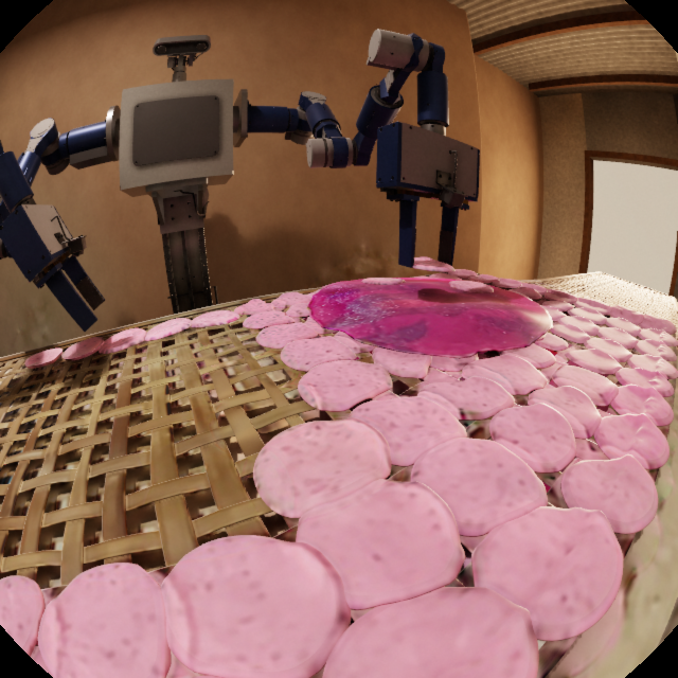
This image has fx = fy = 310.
I'd like to know which is nearer the camera: the woven tray at (x=119, y=547) or the disc at (x=580, y=576).
Answer:
the disc
What's the front-to-back distance from pixel (x=109, y=594) to pixel (x=673, y=342), relative to the camera?
Answer:
20.0 centimeters
Distance from the woven tray at (x=119, y=547) to the disc at (x=580, y=576)?
Answer:
22.9 centimeters
Checking: how far is pixel (x=212, y=152) from my camera right now?
Answer:
58.3 centimeters
What's the distance to pixel (x=12, y=395) from the camera position?
Answer:
23.3 centimeters
How far is pixel (x=109, y=594) to pixel (x=467, y=296)?
Answer:
52.2 centimeters
